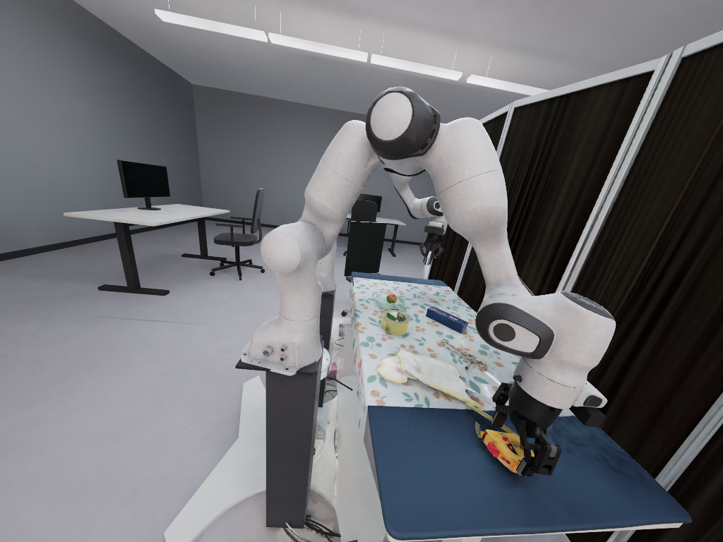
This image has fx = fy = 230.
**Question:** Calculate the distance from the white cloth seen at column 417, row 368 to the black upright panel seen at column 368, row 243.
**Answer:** 1640 millimetres

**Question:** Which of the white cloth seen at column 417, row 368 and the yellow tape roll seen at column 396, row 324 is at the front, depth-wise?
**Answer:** the white cloth

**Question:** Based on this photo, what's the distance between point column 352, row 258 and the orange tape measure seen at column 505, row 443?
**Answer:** 1788 millimetres

